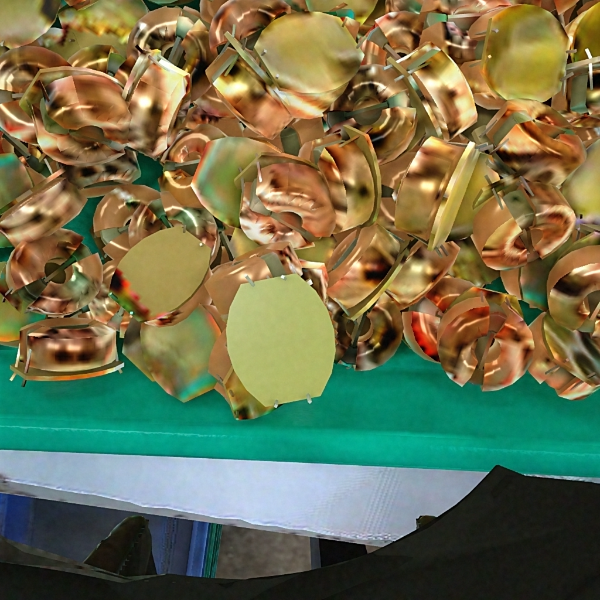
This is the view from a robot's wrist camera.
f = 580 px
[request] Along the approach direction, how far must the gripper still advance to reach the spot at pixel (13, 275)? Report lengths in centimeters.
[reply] 9.7 cm
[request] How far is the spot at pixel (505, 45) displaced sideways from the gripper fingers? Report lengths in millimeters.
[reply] 64 mm to the right
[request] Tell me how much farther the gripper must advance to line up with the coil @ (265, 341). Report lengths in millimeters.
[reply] 55 mm
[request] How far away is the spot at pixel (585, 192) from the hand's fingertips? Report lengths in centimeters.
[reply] 14.5 cm
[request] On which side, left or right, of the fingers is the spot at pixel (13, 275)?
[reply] left
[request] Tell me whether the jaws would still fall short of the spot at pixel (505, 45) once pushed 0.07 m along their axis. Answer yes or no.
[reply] yes
